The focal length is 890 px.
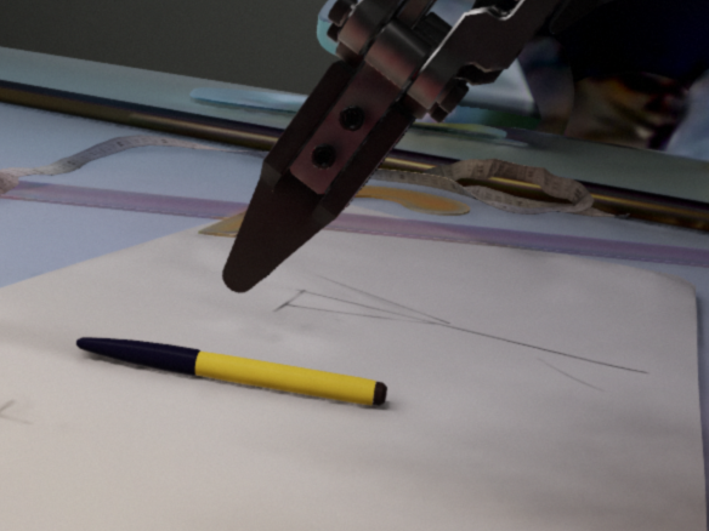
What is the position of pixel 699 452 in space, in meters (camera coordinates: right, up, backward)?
(0.134, -0.074, -0.353)

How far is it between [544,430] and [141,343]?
0.166 metres

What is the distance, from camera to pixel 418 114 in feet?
0.616

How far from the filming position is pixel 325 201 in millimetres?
193

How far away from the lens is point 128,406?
1.075ft

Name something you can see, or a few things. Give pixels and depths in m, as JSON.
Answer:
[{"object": "clear pinkish straight ruler", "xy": [563, 241], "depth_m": 0.675}, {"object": "yellow marker", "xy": [236, 372], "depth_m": 0.355}, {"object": "white tape measure", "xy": [7, 177], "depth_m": 0.619}]

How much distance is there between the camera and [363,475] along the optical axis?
303 mm

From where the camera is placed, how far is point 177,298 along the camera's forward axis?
0.449m

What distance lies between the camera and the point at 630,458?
34.2 cm

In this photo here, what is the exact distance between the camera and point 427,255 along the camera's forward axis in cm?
59.5

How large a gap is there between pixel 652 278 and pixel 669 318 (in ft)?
0.243

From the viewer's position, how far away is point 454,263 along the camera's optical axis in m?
0.583

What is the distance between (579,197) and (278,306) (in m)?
0.427

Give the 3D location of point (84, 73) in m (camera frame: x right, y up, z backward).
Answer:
(-0.425, 0.301, -1.398)
